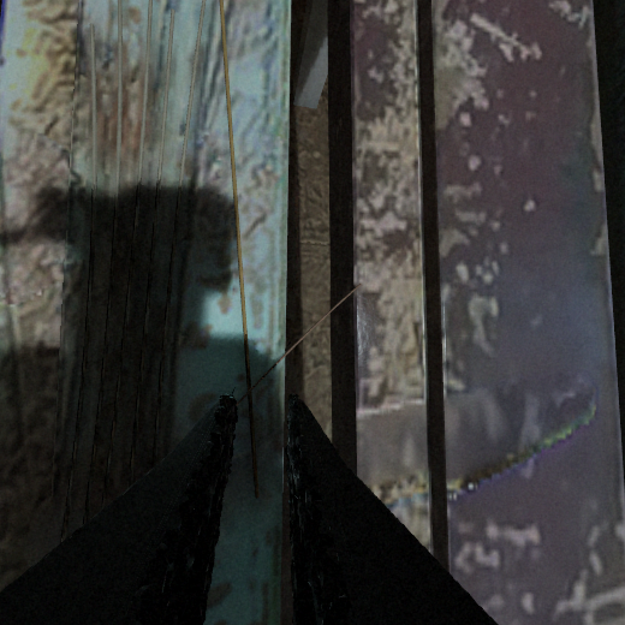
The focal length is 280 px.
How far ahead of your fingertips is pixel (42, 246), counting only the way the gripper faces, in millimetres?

Roughly 50mm ahead of the tips.

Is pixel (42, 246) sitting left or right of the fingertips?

That's left.

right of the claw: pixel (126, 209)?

no

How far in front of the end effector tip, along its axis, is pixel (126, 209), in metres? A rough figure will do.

0.05m along the approach axis.

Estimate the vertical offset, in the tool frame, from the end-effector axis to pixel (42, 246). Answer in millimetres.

It's 44mm up.

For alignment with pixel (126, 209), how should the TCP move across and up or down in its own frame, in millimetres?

Move 61mm left and 61mm up.

